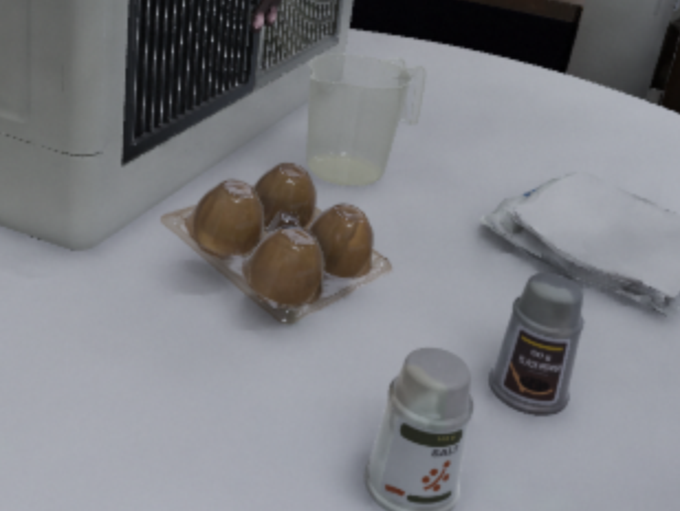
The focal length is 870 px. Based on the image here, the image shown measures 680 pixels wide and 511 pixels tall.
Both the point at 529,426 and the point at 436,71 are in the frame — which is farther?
the point at 436,71

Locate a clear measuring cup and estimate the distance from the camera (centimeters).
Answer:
(337, 128), 66.3 centimeters

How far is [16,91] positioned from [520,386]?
339 millimetres

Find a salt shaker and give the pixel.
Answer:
(417, 465)

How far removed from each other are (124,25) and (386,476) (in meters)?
0.299

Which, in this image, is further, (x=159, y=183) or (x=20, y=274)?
(x=159, y=183)

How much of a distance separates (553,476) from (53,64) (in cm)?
35.2

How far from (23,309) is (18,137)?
0.361 feet

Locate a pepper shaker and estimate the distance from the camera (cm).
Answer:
(540, 307), 45.8 cm

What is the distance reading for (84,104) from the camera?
0.508 metres

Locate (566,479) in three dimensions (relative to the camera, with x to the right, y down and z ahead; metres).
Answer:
(0.110, 0.107, 0.442)

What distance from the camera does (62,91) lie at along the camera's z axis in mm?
505

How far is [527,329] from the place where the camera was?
0.464 meters

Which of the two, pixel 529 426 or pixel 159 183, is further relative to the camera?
pixel 159 183

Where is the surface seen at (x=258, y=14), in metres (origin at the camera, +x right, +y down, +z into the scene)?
(-0.065, -0.191, 0.677)

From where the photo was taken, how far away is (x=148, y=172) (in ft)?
1.958

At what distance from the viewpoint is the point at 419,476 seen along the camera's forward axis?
39.3cm

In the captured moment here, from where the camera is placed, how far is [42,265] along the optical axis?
53.6 centimetres

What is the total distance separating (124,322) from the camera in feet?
1.635

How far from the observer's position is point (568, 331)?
460 millimetres
